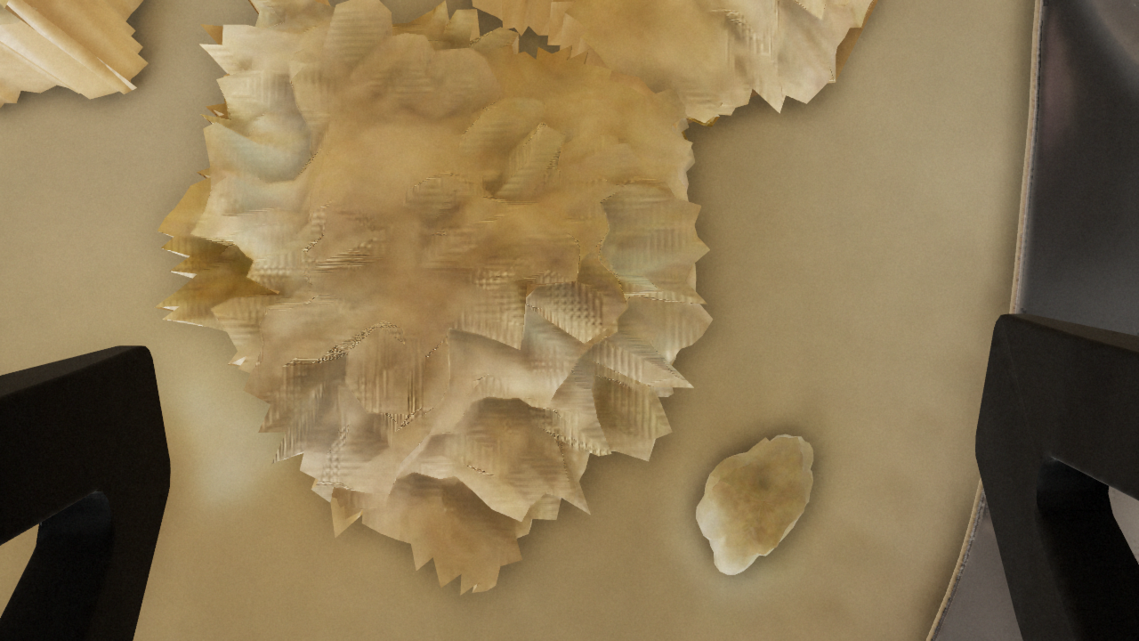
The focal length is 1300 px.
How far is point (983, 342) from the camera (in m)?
0.17
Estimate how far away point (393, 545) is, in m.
0.17
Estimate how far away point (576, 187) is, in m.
0.13
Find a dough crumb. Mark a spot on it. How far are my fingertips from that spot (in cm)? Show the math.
Where the fingertips would meet: at (570, 396), depth: about 11.6 cm
Dough crumb: at (744, 516), depth: about 16.0 cm
Forward = object depth - fingertip depth = 16.0 - 11.6 = 4.4 cm
Right of the fingertips: about 2.1 cm
Down from the fingertips: about 1.7 cm
Distance = sqrt(forward^2 + right^2 + down^2) = sqrt(4.4^2 + 2.1^2 + 1.7^2) = 5.2 cm
